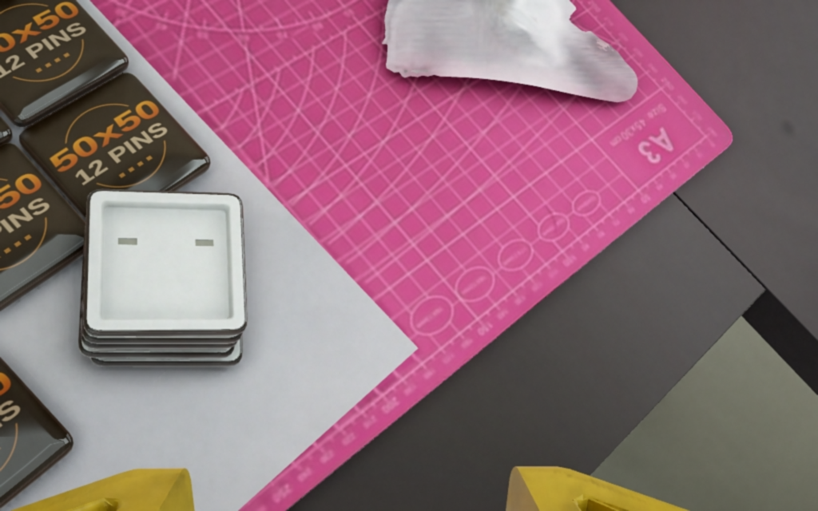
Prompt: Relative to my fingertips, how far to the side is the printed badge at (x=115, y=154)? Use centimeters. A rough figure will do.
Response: 9 cm to the left.

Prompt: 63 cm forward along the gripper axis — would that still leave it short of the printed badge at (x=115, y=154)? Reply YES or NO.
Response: NO.

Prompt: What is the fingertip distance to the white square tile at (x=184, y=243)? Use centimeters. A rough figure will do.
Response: Roughly 24 cm.

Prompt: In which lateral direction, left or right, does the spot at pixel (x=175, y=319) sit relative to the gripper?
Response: Left.

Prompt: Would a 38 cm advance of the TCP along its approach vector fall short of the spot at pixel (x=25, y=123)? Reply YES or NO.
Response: NO.

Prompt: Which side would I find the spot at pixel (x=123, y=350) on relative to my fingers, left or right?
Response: Left.

